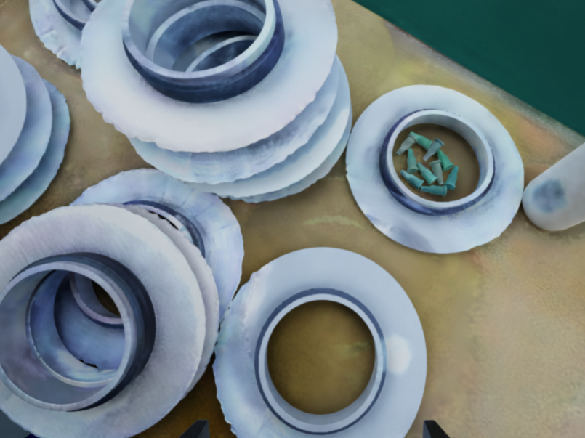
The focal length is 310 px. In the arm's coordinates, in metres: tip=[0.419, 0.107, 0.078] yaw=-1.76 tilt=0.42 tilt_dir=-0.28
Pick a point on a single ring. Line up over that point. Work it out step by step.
Single ring: at (490, 204)
Spot straight below the gripper: (317, 390)
Offset right in the image ~ 0.104 m
Offset up in the image ~ 0.100 m
Image right, in the arm's axes = (cos(yaw), sin(yaw)) = (cos(-1.76), sin(-1.76)) = (-0.188, -0.982)
Image up, in the arm's axes = (-sin(yaw), cos(yaw)) = (0.982, -0.188)
Move = offset right * image right + offset up * image up = 0.104 * (-0.188, -0.982) + 0.100 * (0.982, -0.188) = (0.079, -0.121) m
Target = tip + move = (0.419, 0.107) + (0.079, -0.121) = (0.498, -0.014) m
Length of the move = sqrt(0.079**2 + (-0.121)**2) = 0.145 m
Already lined up (within 0.02 m)? 0.145 >= 0.02, so no
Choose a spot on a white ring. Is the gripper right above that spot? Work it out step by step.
White ring: at (42, 315)
Spot straight below the gripper: (317, 390)
Offset right in the image ~ -0.134 m
Offset up in the image ~ 0.040 m
Image right, in the arm's axes = (cos(yaw), sin(yaw)) = (cos(-1.76), sin(-1.76)) = (-0.188, -0.982)
Image up, in the arm's axes = (-sin(yaw), cos(yaw)) = (0.982, -0.188)
Move = offset right * image right + offset up * image up = -0.134 * (-0.188, -0.982) + 0.040 * (0.982, -0.188) = (0.064, 0.124) m
Target = tip + move = (0.419, 0.107) + (0.064, 0.124) = (0.483, 0.231) m
Length of the move = sqrt(0.064**2 + 0.124**2) = 0.140 m
Lined up (within 0.02 m)? 0.140 >= 0.02, so no
